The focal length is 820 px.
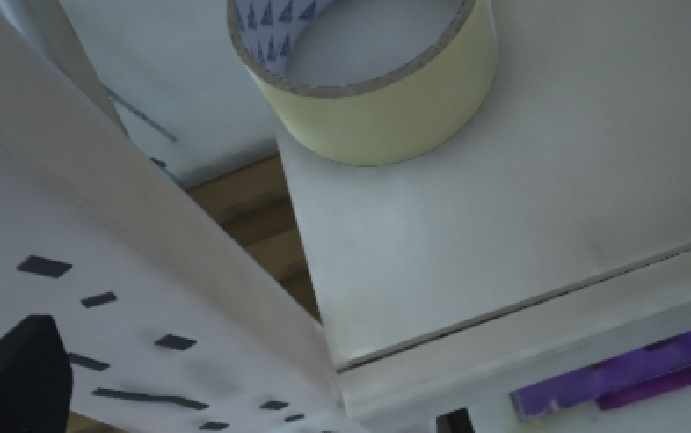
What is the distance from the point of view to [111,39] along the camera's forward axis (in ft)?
2.28

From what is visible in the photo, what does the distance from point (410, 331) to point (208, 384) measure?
7.0 centimetres

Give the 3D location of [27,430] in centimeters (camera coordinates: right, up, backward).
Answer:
(-4.0, -2.7, -10.3)

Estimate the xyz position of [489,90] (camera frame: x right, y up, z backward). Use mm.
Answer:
(49, 43, -281)

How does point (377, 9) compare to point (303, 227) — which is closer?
point (303, 227)

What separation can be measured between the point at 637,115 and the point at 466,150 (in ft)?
0.18

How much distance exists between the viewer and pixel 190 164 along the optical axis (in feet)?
2.87

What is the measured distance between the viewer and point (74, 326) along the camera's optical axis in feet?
0.54

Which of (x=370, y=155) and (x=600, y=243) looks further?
(x=370, y=155)

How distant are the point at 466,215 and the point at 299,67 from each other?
0.09 meters

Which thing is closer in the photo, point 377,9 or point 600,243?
point 600,243

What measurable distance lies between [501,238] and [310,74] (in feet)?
0.32

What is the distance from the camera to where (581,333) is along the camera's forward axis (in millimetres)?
239

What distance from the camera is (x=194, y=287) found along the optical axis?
168 mm

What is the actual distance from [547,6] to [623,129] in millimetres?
56

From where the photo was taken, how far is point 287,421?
0.25 meters

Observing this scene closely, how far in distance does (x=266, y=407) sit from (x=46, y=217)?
12.2 cm

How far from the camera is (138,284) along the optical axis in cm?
15.7

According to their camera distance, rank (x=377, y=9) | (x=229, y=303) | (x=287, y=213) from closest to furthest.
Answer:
(x=229, y=303), (x=377, y=9), (x=287, y=213)

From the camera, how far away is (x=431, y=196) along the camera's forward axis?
0.27 m

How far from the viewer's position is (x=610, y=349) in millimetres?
254

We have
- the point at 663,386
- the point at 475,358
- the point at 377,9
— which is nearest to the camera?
the point at 475,358

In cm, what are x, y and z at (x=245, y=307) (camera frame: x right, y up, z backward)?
(-2.4, -2.2, -19.6)
